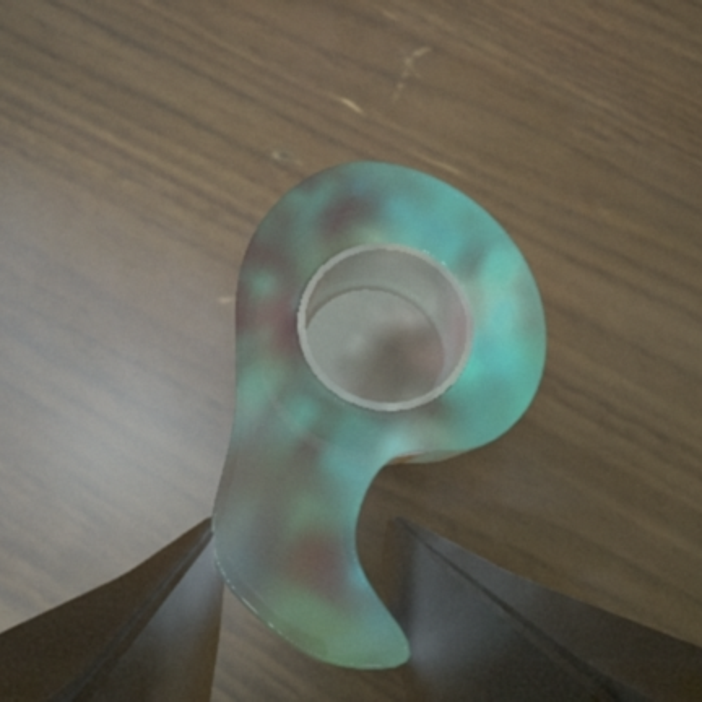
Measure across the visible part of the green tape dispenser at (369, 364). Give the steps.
True span ≈ 7.6 cm
Opposite edges: (251, 613), (453, 188)
Span in the image = √((453 - 251)² + (613 - 188)²) = 471 px
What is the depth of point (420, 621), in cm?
8.1
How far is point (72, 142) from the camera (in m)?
0.168
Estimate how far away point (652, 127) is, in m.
0.170
